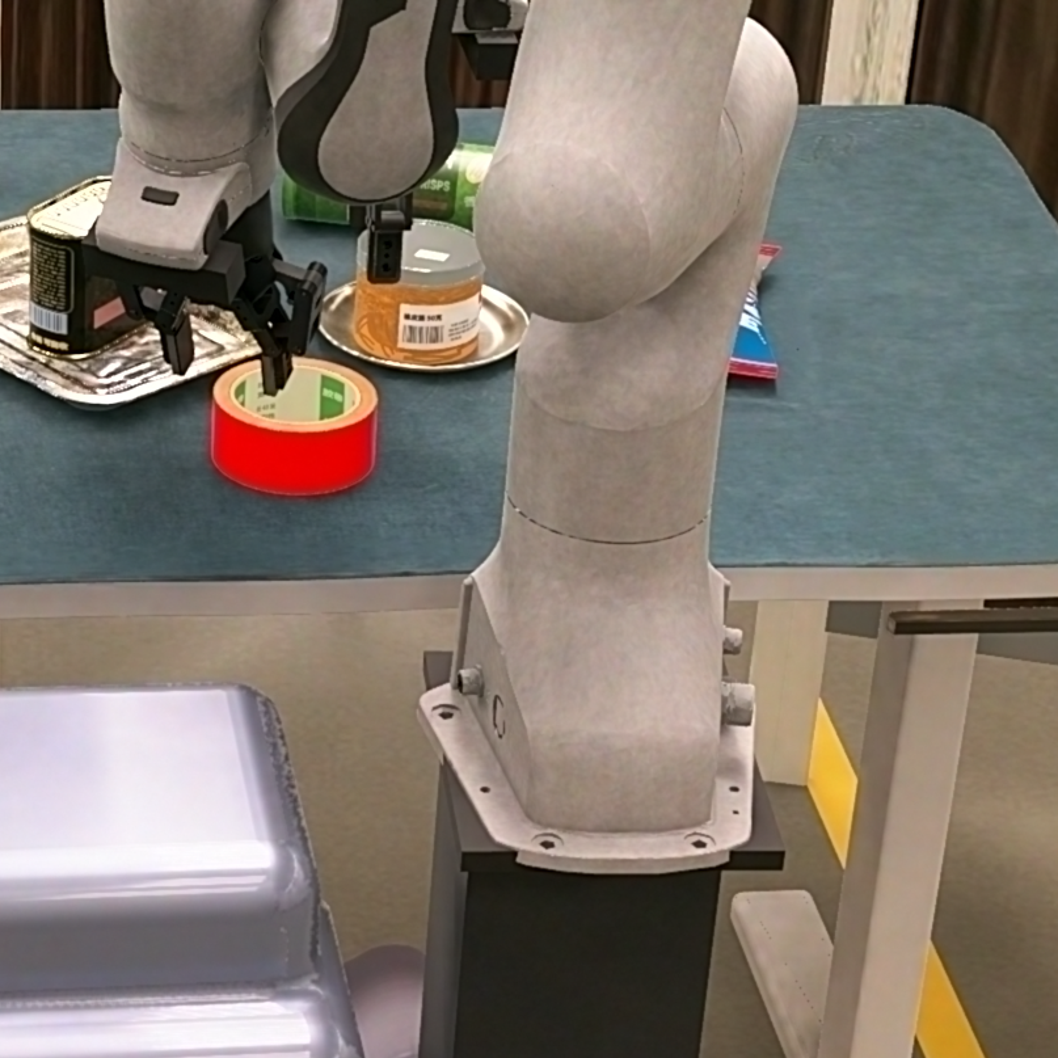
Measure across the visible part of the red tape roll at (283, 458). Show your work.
Real span ≈ 10.0 cm
Edge pixels: (212, 426), (375, 426)
Span in pixels = 375 - 212 = 163 px
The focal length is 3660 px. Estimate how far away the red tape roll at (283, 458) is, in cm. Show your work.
Depth = focal length × real span / span in pixels = 3660 × 10.0 / 163 = 224.5 cm
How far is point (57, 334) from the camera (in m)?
2.37
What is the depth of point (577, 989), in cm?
203.4
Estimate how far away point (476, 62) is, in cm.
229.4
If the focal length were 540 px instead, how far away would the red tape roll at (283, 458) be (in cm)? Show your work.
Depth = focal length × real span / span in pixels = 540 × 10.0 / 163 = 33.1 cm
